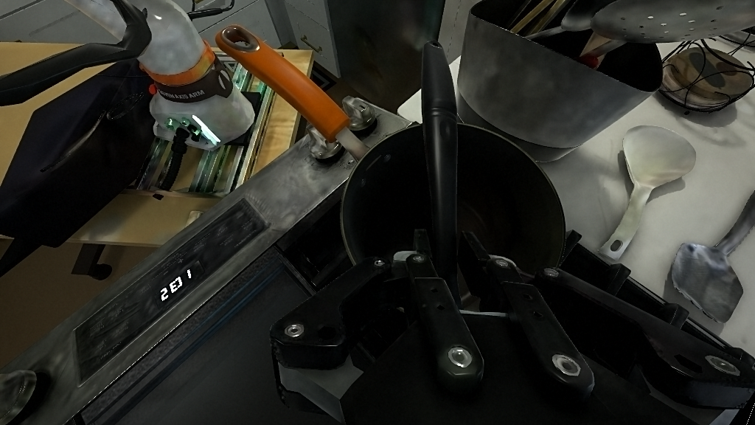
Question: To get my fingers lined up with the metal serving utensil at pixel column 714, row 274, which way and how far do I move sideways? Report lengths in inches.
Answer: Right: 13.9 inches

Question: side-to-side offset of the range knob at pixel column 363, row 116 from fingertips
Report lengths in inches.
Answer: Left: 3.1 inches

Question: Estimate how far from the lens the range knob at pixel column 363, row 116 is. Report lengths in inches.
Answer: 15.2 inches

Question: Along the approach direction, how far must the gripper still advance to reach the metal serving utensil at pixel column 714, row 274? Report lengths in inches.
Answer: 5.9 inches

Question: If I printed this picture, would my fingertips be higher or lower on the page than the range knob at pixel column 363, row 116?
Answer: Lower

